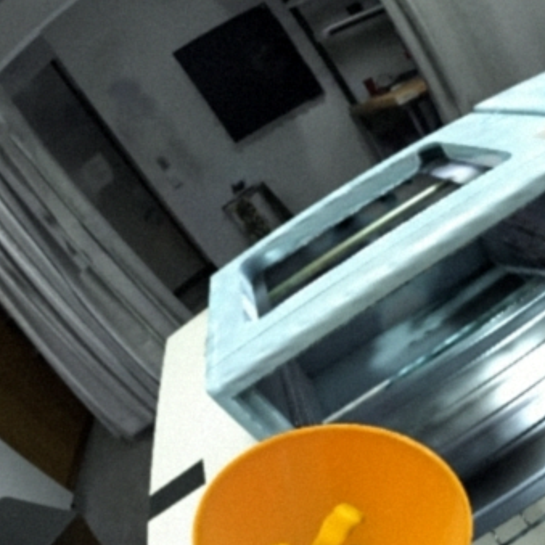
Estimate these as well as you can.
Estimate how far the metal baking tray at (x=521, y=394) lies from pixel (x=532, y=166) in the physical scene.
0.14 m

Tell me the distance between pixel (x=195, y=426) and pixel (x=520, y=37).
1.41 m

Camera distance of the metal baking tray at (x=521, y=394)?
0.20 m

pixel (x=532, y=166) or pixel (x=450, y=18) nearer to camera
pixel (x=532, y=166)

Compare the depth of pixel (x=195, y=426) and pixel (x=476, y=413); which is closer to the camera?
pixel (x=476, y=413)

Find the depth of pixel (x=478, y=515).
0.16 m

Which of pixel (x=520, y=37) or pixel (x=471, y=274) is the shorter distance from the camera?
pixel (x=471, y=274)

